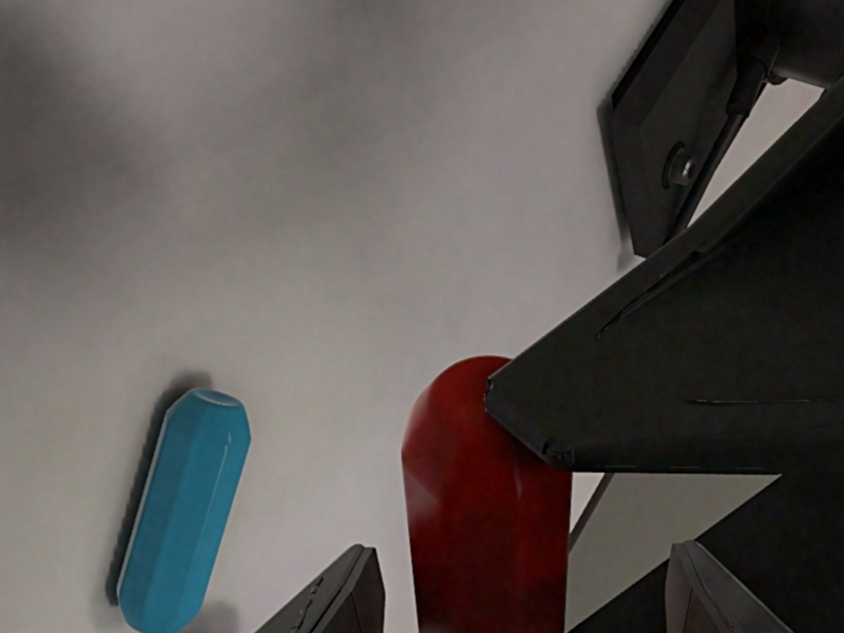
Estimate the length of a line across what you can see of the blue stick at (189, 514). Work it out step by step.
Physical span ≈ 1.7 cm
Edge pixels: (141, 501), (225, 525)
Span in pixels = sqrt((225 - 141)^2 + (525 - 501)^2) = 87 px
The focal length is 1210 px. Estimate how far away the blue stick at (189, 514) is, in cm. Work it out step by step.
Distance from the camera = focal length * physical span / span in pixels = 1210 * 1.7 / 87 = 23.6 cm
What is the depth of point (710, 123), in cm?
41.8
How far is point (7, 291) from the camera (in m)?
0.200
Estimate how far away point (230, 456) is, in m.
0.243
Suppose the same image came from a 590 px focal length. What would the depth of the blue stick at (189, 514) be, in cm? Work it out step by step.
Distance from the camera = focal length * physical span / span in pixels = 590 * 1.7 / 87 = 11.5 cm
